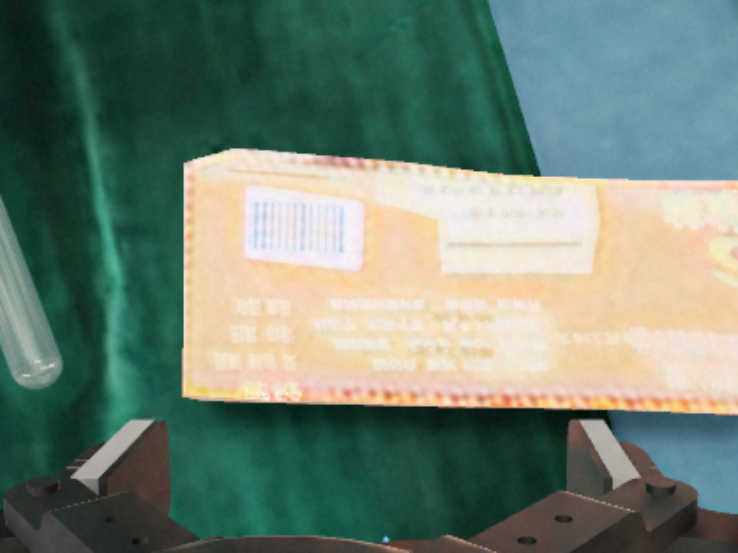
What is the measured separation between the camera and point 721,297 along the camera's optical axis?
31.7 centimetres

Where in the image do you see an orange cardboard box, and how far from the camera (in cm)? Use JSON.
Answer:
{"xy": [329, 242], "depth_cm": 32.8}

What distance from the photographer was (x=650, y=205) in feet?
1.053

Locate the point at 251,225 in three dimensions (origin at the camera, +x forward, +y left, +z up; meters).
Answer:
(0.330, 0.042, 0.019)

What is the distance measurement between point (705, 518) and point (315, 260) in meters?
0.202

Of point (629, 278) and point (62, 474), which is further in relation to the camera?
point (629, 278)

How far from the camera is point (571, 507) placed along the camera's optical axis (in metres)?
0.126

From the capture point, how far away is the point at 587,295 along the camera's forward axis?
0.320 m

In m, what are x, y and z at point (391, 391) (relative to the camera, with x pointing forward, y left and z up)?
(0.319, -0.008, -0.041)

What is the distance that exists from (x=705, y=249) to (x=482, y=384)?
94 millimetres

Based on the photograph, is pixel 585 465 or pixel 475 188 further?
pixel 475 188

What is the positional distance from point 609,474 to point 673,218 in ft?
0.613

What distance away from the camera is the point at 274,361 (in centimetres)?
32.3

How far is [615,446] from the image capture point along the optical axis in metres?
0.169

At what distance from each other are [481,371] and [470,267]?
38mm

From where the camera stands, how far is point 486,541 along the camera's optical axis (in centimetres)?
11.6

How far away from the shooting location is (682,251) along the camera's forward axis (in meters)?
0.319
